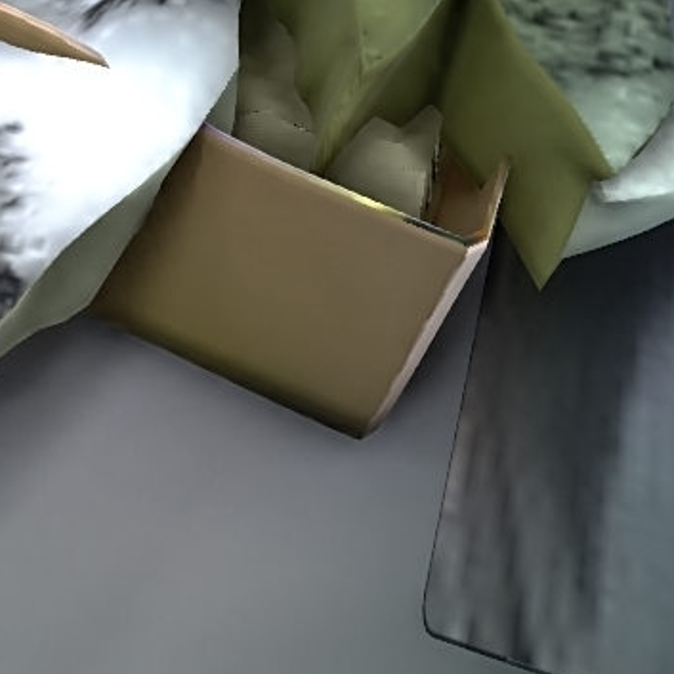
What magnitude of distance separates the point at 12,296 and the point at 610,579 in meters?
0.089

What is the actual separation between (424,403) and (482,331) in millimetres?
20

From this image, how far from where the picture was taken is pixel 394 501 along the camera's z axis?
0.529ft

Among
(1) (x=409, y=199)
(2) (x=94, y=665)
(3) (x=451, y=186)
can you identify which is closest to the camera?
(2) (x=94, y=665)

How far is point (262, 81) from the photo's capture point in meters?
0.166

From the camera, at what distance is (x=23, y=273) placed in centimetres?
13.1

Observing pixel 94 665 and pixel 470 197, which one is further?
pixel 470 197

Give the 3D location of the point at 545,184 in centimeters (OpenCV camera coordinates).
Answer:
(2.8, -2.1, 15.4)

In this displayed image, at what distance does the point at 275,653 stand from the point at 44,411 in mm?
48

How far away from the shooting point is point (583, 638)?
15.1cm

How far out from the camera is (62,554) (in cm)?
14.4

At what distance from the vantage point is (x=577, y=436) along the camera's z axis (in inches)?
6.92

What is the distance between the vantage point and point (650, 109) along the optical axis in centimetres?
14.7

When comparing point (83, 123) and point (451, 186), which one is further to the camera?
point (451, 186)

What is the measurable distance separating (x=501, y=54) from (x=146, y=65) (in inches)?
1.93

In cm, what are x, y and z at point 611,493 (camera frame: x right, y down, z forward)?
(4.0, 2.2, 16.9)

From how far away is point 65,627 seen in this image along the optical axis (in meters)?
0.137

